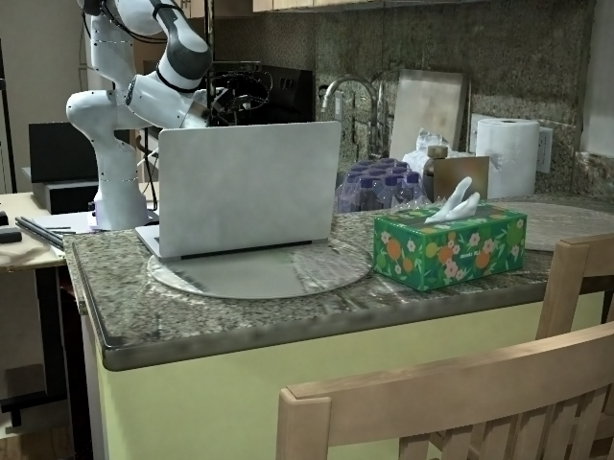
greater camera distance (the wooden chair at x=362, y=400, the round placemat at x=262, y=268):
The round placemat
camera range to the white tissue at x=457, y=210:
114.5 centimetres
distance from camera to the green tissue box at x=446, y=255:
107.9 centimetres
